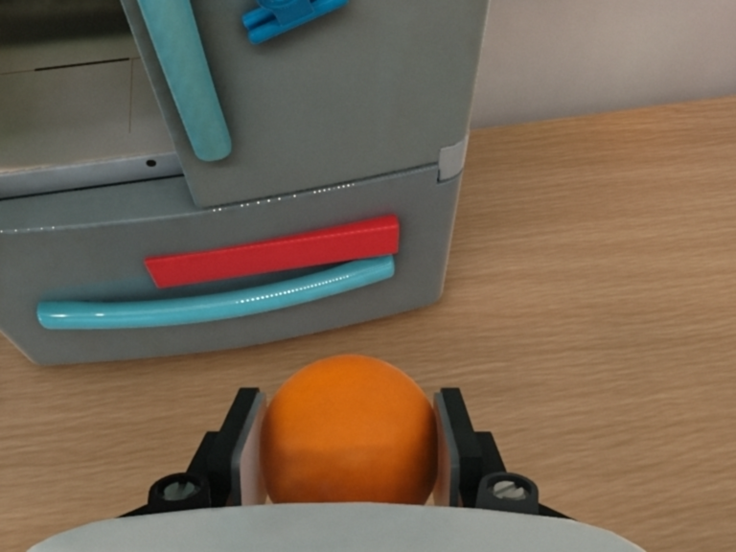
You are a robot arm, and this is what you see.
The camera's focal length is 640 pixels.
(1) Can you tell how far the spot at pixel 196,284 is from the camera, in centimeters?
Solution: Roughly 47.4 cm from the viewpoint.
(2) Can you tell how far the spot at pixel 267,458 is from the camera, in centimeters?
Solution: Roughly 16.1 cm from the viewpoint.
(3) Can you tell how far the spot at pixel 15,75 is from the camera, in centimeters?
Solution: Roughly 45.8 cm from the viewpoint.
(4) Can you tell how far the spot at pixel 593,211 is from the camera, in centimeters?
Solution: Roughly 66.5 cm from the viewpoint.
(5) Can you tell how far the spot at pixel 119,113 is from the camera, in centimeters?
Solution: Roughly 43.6 cm from the viewpoint.
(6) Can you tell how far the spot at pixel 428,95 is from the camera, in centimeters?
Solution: Roughly 37.7 cm from the viewpoint.
